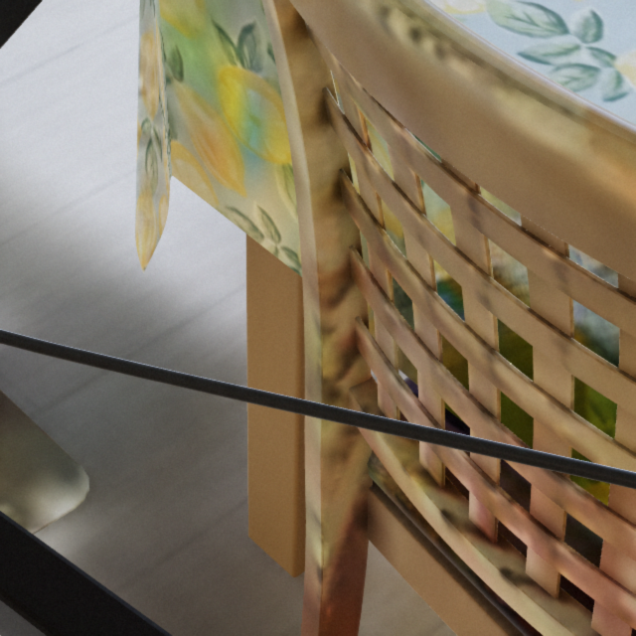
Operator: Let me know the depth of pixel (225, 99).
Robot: 1326 millimeters.
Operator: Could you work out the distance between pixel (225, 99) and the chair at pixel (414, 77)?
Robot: 520 millimeters.
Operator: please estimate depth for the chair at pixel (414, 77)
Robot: 820 millimeters.
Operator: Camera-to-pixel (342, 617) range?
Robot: 1418 millimeters.
